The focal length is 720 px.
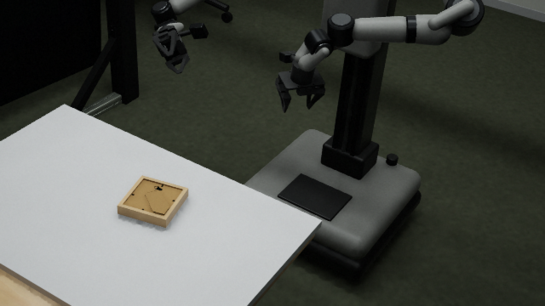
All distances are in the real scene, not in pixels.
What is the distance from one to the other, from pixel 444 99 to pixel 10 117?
187.9 centimetres

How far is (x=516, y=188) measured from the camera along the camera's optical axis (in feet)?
9.095

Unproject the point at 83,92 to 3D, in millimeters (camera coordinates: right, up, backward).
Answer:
(-749, 242, -2858)

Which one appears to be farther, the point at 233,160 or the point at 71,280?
the point at 233,160

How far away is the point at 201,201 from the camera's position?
167.3cm

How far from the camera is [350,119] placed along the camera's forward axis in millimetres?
2327

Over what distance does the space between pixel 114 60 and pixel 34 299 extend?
65.86 inches

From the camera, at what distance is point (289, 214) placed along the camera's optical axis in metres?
1.657

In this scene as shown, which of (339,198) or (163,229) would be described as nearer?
(163,229)

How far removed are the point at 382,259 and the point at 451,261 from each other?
235mm

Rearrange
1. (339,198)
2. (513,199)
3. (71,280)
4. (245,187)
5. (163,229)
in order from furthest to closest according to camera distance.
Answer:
(513,199) > (339,198) > (245,187) > (163,229) > (71,280)

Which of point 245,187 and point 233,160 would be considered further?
point 233,160

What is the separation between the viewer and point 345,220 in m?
2.256

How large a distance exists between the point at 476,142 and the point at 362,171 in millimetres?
825

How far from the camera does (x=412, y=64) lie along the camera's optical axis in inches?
138.46

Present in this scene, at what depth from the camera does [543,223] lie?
2612 millimetres

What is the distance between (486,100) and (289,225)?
1.947 meters

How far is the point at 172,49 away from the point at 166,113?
3.707 ft

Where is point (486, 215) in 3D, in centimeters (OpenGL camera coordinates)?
(78.2, -22.9, -262.9)

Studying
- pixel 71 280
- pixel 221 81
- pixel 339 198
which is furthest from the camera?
pixel 221 81

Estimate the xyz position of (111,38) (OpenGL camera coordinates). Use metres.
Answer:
(-0.647, 0.459, -2.885)

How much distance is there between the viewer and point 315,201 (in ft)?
7.573

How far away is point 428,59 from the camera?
11.691 ft
